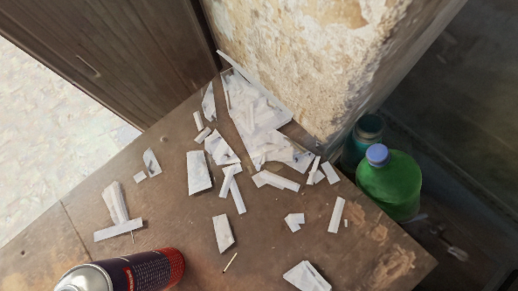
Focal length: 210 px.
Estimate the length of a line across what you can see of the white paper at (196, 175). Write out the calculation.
Real size ≈ 7.7 cm
Endpoints: (190, 152), (200, 190)
Size in pixels = √((200 − 190)² + (190 − 152)²) = 39 px
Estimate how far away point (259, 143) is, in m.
0.381
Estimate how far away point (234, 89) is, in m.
0.421
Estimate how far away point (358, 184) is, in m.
0.368
